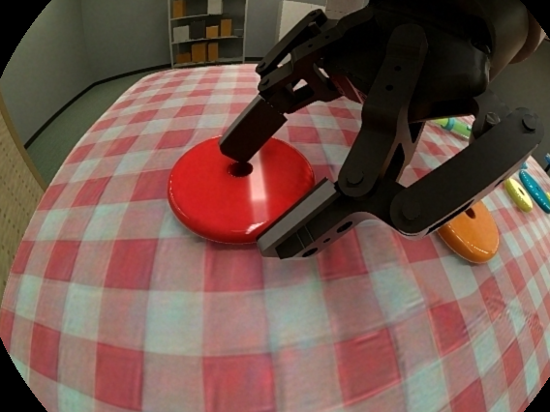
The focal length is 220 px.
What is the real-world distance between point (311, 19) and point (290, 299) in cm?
15.4

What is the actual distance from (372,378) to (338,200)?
0.269 ft

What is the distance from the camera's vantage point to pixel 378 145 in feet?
0.186

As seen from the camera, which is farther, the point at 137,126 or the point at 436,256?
the point at 137,126

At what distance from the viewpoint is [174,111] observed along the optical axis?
21.8 centimetres

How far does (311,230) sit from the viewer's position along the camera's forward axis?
7.1 cm

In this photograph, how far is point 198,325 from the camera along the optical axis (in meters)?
0.084

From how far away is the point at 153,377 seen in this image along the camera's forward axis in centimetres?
6.4

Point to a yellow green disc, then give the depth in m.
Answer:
(516,195), 0.162 m

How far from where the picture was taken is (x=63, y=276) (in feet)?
0.278

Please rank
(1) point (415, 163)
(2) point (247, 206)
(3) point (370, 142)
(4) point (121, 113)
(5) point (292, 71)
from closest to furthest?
1. (3) point (370, 142)
2. (5) point (292, 71)
3. (2) point (247, 206)
4. (1) point (415, 163)
5. (4) point (121, 113)

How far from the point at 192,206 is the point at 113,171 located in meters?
0.103

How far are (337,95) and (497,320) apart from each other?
0.626 ft

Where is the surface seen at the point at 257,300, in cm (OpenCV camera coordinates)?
(-0.9, 4.4, 9.5)

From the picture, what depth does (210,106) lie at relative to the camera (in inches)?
8.91

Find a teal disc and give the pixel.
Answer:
(525, 179)

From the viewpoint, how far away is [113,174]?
145mm

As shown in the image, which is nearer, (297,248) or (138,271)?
(297,248)

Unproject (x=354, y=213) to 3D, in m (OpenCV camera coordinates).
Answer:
(0.024, 0.002, 0.063)
